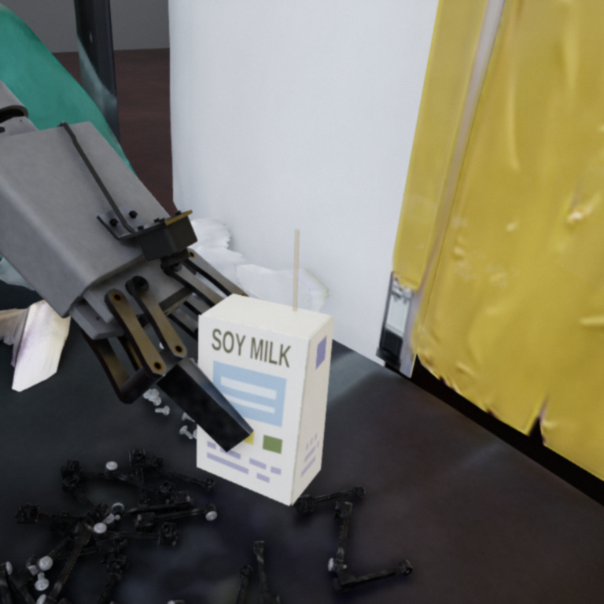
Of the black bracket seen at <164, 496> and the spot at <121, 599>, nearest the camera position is the spot at <121, 599>.
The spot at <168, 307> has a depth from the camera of 0.364 meters.
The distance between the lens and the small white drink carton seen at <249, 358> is 0.338 meters.
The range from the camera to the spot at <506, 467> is 0.466 meters.
